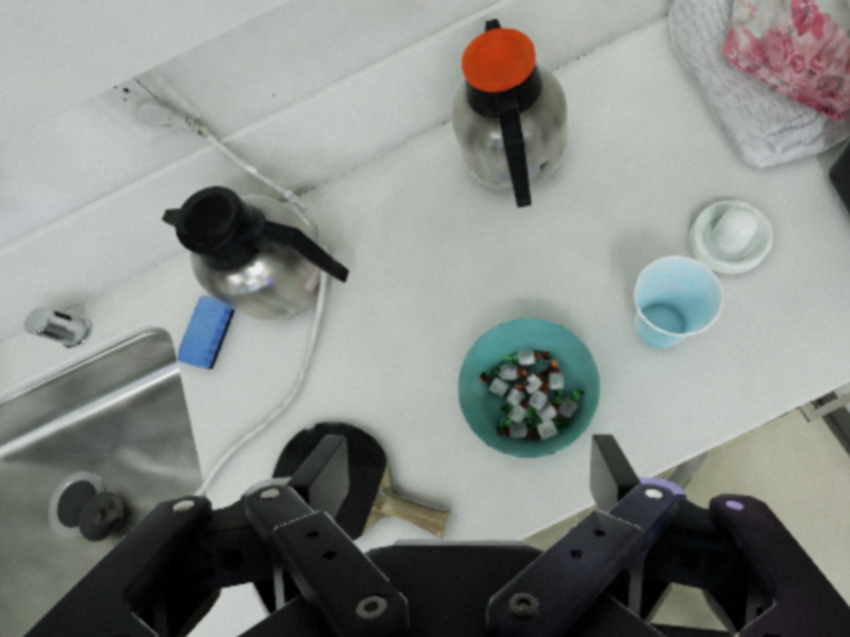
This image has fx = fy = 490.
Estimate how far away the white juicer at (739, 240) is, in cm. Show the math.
True span: about 9.8 cm
Edges: (696, 219), (766, 254)
Span in the image = sqrt((766 - 696)^2 + (254 - 219)^2) = 78 px
Depth = focal length * true span / span in the image = 490 * 9.8 / 78 = 61.6 cm
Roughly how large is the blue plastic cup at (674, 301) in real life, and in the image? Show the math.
True span: about 9.4 cm
Edges: (633, 301), (723, 301)
Span in the image = 723 - 633 = 90 px
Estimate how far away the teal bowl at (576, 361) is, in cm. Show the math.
True span: about 17.1 cm
Edges: (529, 317), (529, 458)
Span in the image = 458 - 317 = 141 px
Depth = focal length * true span / span in the image = 490 * 17.1 / 141 = 59.4 cm
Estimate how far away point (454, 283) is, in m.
0.72
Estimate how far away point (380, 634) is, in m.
0.08
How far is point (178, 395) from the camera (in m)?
0.90
